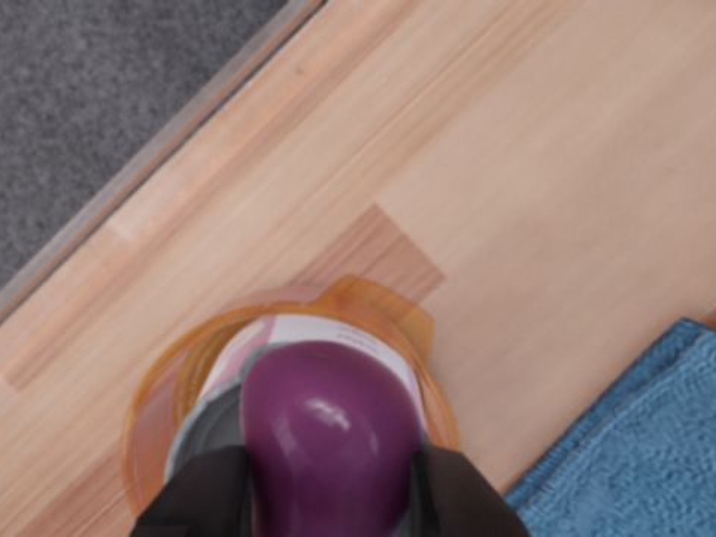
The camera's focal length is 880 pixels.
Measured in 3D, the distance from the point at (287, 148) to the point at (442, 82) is forty-seven millimetres.
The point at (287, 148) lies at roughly two hundred forty-nine millimetres from the camera.
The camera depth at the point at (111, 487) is two hundred seventy-one millimetres.
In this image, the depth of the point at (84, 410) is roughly two hundred sixty-five millimetres.
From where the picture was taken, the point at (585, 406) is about two hundred sixty-five millimetres away.
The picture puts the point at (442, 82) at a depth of two hundred forty-six millimetres.
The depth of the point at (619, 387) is two hundred sixty millimetres.
